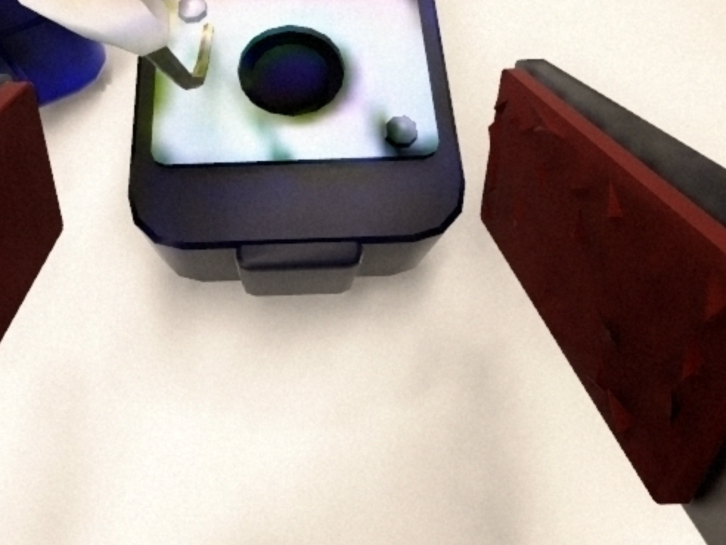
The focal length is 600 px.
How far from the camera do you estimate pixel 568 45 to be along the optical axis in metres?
0.12

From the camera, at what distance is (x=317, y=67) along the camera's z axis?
0.08m

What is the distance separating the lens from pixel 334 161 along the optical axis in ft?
0.27

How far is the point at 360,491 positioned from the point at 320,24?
0.07 metres

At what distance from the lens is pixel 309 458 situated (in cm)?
9.6

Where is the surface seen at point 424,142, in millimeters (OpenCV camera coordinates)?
(8, -18, 82)

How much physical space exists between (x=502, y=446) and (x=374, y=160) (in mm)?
48

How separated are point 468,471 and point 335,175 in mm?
49

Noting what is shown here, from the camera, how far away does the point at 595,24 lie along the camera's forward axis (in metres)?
0.12

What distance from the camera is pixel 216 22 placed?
0.08m

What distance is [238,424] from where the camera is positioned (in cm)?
9.6

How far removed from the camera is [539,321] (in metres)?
0.11

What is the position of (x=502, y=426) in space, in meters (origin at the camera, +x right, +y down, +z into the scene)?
(0.020, 0.022, 0.101)

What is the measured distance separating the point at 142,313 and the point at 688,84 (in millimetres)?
109

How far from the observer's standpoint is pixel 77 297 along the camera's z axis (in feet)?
0.32

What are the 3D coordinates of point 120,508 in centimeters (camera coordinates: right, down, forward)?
(-3.7, 3.4, 9.1)

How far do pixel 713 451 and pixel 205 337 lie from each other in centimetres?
7.0

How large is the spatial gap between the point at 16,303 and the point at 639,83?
0.11 meters
